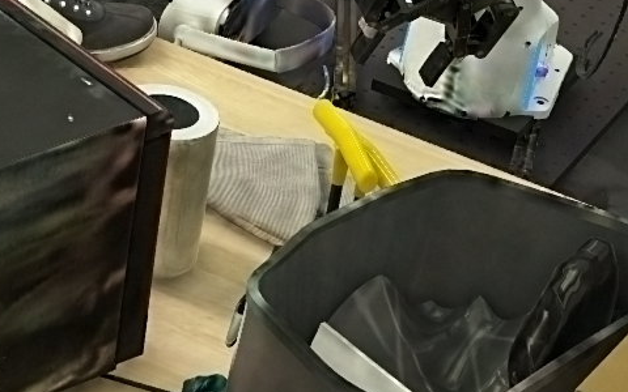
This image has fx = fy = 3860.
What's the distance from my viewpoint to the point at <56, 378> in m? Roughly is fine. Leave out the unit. 3.3
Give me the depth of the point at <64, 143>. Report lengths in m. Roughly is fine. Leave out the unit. 3.2
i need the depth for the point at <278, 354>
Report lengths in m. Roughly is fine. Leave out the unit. 3.0
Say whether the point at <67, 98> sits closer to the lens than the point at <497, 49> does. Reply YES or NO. YES
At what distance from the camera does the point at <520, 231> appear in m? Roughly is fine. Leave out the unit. 3.2
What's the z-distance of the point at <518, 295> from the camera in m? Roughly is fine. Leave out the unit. 3.3
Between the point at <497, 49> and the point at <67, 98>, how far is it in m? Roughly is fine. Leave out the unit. 0.9
